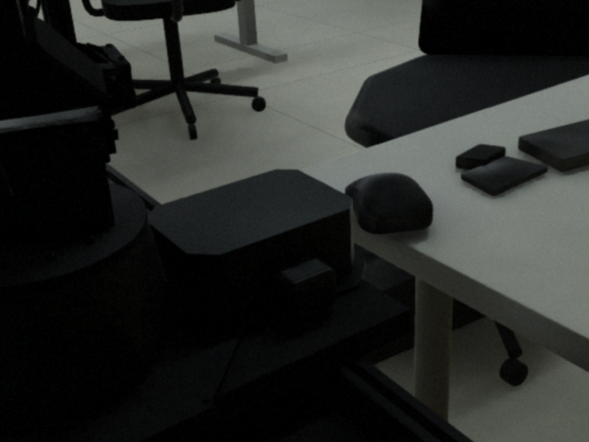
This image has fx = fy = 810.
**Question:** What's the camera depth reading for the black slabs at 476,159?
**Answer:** 30.4 inches

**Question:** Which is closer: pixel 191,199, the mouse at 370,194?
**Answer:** pixel 191,199

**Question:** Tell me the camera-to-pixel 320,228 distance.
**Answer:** 18.9 inches

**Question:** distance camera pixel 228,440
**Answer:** 16.9 inches

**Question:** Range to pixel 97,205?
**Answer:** 16.1 inches

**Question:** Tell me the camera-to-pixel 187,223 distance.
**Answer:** 19.0 inches

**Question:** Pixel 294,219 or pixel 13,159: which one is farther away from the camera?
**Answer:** pixel 294,219

